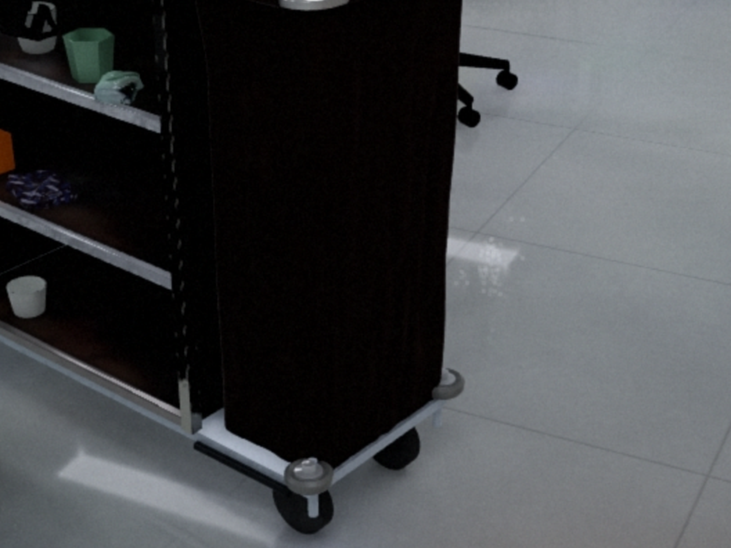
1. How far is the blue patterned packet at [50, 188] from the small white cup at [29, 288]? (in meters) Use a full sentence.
Measured point to point, the blue patterned packet at [50, 188] and the small white cup at [29, 288] are 0.31 m apart.
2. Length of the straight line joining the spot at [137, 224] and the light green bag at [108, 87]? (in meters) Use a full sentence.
The 3D distance between the spot at [137, 224] and the light green bag at [108, 87] comes to 0.36 m.
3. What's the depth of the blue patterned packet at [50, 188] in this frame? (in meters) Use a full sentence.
The scene depth at the blue patterned packet at [50, 188] is 2.78 m.
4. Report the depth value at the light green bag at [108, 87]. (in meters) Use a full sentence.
The distance between the lens and the light green bag at [108, 87] is 2.41 m.
